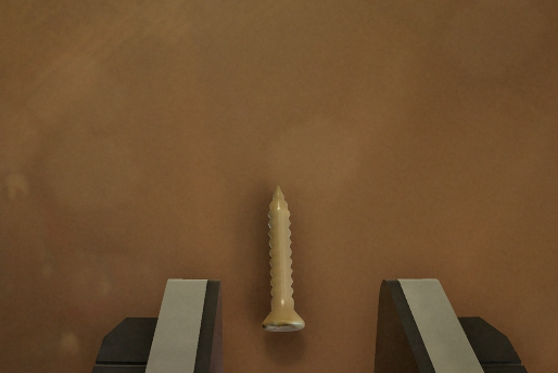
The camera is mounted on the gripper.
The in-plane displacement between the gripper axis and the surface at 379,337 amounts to 1.0cm to the right and 0.2cm up.
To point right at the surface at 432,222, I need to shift 2.5cm to the right and 0.1cm up.
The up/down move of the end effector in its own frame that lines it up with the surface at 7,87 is 2.2cm up.
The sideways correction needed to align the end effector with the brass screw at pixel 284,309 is 0.1cm to the left.
